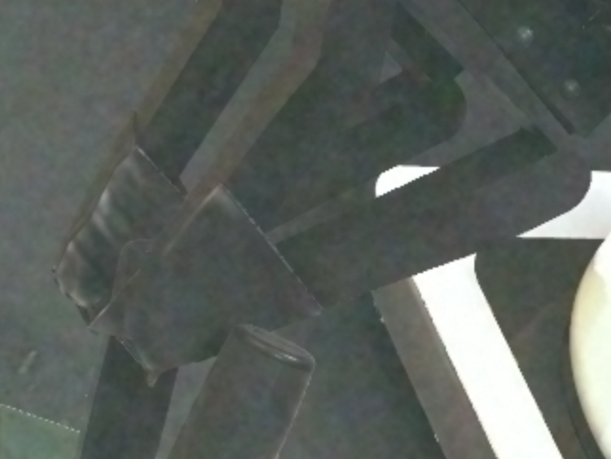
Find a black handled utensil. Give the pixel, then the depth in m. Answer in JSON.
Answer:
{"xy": [245, 387], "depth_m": 0.650}

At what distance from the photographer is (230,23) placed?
0.70 metres

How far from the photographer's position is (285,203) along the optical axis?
71.1cm

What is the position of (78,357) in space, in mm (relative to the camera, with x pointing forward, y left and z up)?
(885, 49, -28)

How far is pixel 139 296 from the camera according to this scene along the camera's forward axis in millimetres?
662

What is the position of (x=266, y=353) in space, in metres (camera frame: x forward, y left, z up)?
(0.649, 0.006, -0.020)

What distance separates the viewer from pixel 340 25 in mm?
645

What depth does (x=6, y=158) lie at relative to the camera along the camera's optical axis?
0.91 meters

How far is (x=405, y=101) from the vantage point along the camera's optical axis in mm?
716

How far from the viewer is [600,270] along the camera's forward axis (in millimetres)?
899

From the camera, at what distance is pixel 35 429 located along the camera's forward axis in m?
0.80
